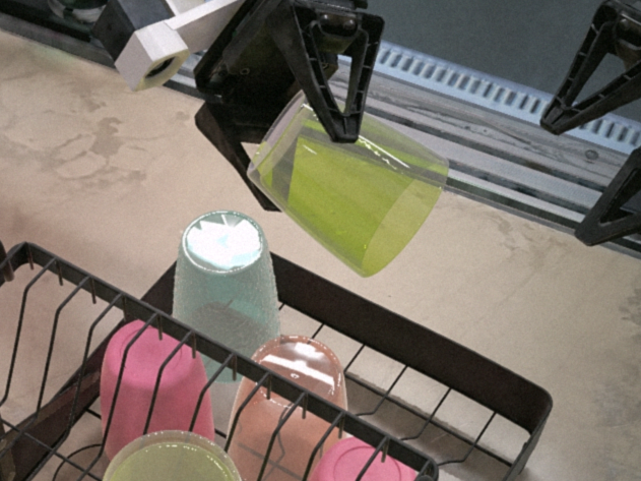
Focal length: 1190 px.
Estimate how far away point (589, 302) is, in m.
0.926
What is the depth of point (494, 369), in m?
0.811
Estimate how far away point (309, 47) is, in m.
0.648
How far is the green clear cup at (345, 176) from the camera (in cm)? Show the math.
Physical size ≈ 7.5 cm
Edge pixels: (307, 234), (382, 121)
Size in pixels = √((382 − 307)² + (234 − 121)²) = 136 px
Depth = focal length × physical size / size in pixels = 1190 × 7.5 / 136 = 65.6 cm
